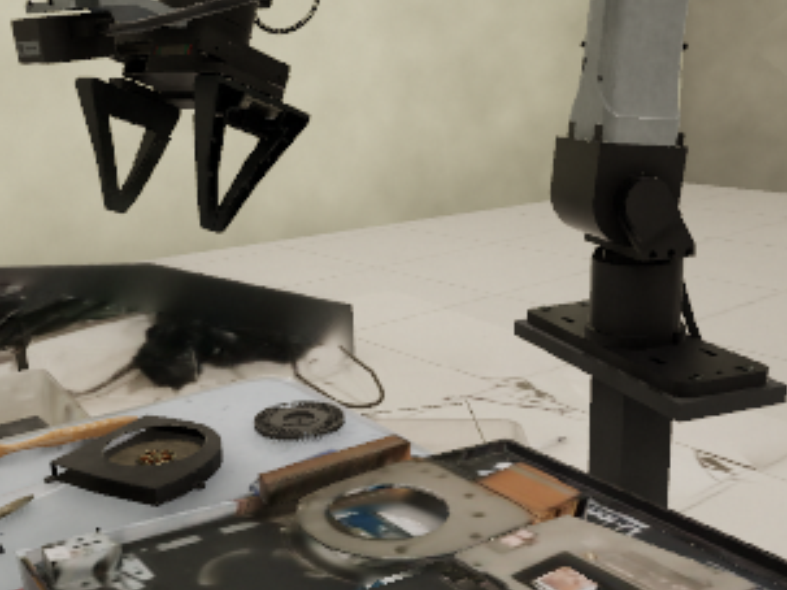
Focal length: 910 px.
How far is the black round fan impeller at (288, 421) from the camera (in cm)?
59.0
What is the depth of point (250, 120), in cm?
49.8
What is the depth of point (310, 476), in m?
0.424
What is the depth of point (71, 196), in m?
2.390
